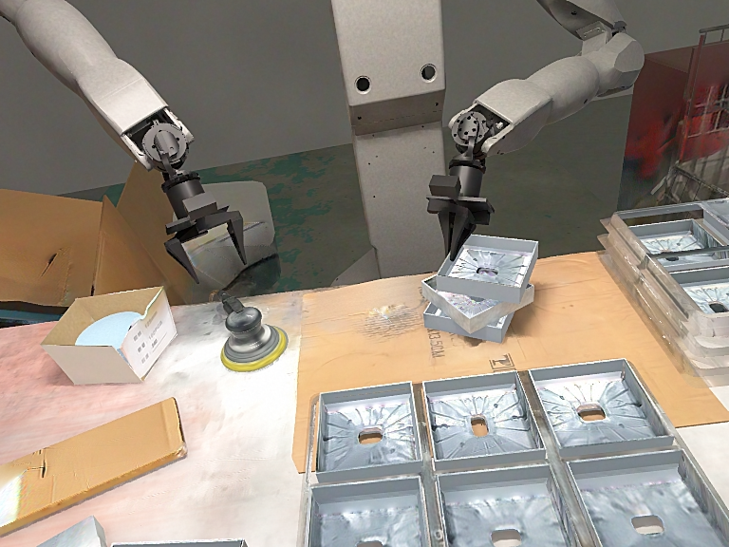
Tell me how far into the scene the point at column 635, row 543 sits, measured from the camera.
roughly 52.6 cm

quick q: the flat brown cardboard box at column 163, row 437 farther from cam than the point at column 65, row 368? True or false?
false

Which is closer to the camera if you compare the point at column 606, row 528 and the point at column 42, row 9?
the point at column 606, row 528

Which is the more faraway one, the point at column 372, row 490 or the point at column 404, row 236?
the point at column 404, row 236

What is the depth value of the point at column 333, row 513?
roughly 60.1 cm

